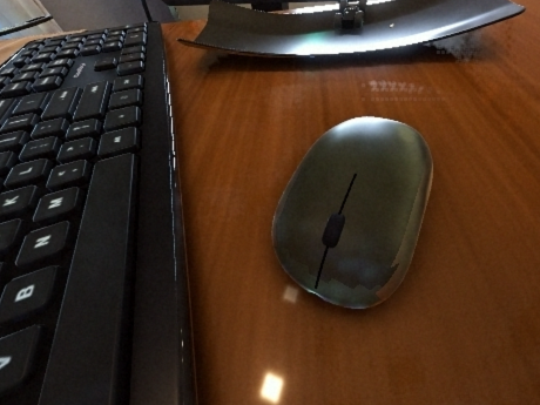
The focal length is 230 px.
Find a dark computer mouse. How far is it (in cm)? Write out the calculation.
Pixel: (357, 207)
Endpoints: (285, 189), (420, 228)
Size in the image = √((420 - 285)² + (228 - 189)²) = 141 px
Physical size ≈ 4.8 cm
Distance = focal length · physical size / size in the image = 230 · 4.8 / 141 = 7.8 cm
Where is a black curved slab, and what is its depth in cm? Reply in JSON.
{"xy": [289, 39], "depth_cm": 22.9}
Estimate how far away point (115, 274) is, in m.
0.076
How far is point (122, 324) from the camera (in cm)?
6.7
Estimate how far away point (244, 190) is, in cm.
11.4
